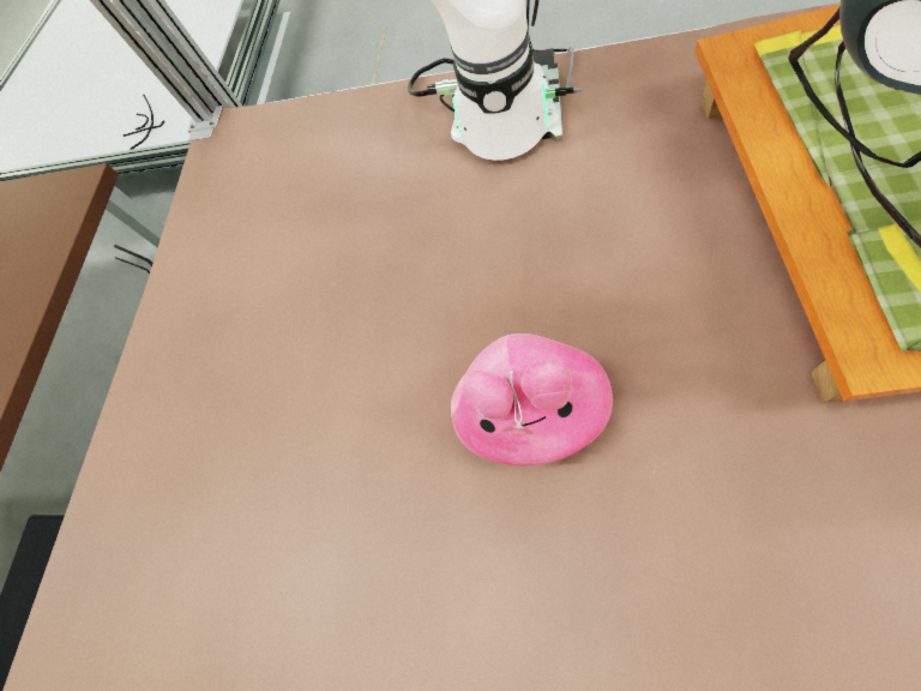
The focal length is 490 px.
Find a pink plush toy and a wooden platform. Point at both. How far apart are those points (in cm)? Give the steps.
Pink plush toy: at (518, 416), depth ≈ 52.5 cm
Wooden platform: at (855, 317), depth ≈ 52.1 cm
Gap in the image plane ≈ 37.4 cm
Depth gap = 52.5 - 52.1 = 0.4 cm
Distance = √(gap in the image plane² + depth gap²) = √(37.4² + 0.4²) = 37.4 cm
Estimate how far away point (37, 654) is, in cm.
67.9
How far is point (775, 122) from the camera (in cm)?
64.0
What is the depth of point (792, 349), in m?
0.619
